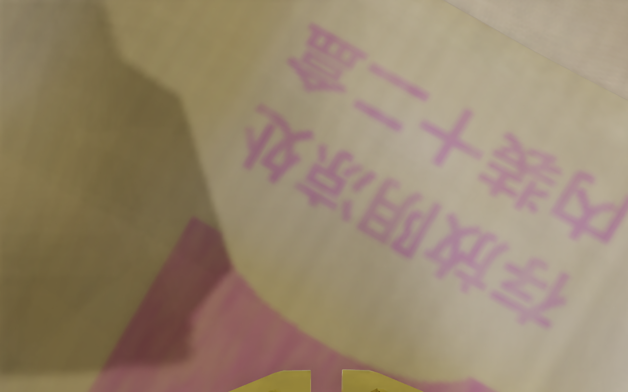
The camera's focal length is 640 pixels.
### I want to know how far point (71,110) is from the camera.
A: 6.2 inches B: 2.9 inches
A

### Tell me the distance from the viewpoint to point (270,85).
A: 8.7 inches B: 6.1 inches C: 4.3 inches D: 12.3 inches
B

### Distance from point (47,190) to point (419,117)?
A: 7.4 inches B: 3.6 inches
B

